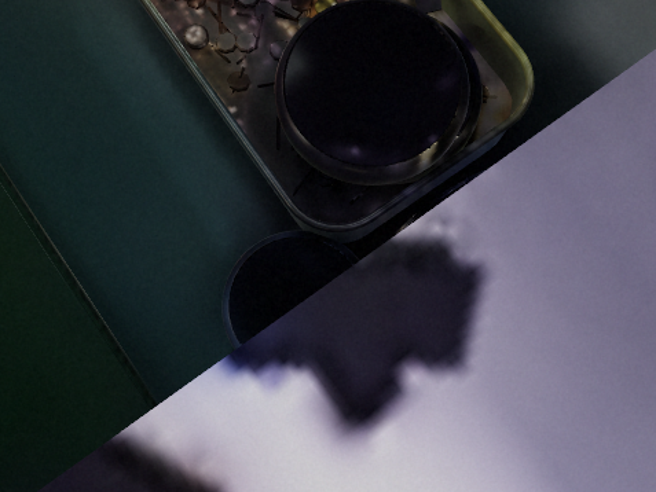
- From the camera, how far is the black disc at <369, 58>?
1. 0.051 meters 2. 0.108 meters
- 2.
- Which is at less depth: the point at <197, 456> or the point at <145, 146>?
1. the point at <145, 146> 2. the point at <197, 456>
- 2.
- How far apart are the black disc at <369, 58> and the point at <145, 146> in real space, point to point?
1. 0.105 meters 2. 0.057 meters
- 2.
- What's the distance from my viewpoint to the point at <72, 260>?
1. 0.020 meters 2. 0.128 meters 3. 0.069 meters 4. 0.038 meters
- 2.
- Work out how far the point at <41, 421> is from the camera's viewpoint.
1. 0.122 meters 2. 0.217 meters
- 1.
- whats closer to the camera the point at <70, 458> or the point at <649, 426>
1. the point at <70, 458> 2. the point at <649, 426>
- 2.
